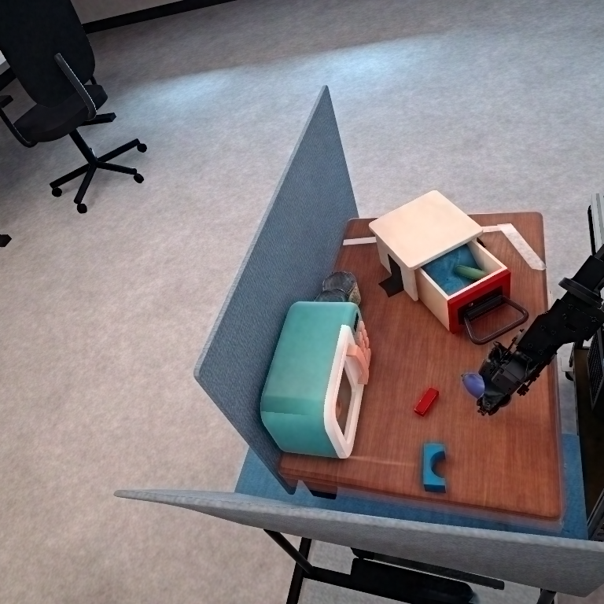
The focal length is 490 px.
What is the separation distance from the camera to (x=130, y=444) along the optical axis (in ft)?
5.571

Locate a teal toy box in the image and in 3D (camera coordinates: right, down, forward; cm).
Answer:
(332,385), at (4.1, 11.4, 66.4)

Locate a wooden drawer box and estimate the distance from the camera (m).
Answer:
(404,234), 0.886 m

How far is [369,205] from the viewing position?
2182 millimetres

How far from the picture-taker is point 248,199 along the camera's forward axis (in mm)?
2469

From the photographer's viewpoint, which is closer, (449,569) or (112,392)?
(449,569)

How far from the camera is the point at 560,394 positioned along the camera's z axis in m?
1.408

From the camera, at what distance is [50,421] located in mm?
1864

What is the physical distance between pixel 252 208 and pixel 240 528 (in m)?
1.496

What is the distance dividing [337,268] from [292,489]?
442 millimetres

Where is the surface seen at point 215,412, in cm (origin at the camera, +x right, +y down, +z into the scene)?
(-29.7, 38.2, 168.8)

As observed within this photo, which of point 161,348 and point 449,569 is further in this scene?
point 161,348

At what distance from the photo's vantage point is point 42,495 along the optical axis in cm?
166.1

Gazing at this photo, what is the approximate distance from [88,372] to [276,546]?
108.7cm

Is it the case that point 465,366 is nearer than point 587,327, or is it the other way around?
point 587,327

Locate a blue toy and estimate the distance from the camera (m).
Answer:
(434, 481), 0.667 m

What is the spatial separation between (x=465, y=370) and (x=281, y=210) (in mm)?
394

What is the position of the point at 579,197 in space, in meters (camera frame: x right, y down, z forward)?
(1.063, -0.400, 1.875)

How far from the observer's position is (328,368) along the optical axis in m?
0.683

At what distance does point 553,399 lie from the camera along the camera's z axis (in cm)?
73.0
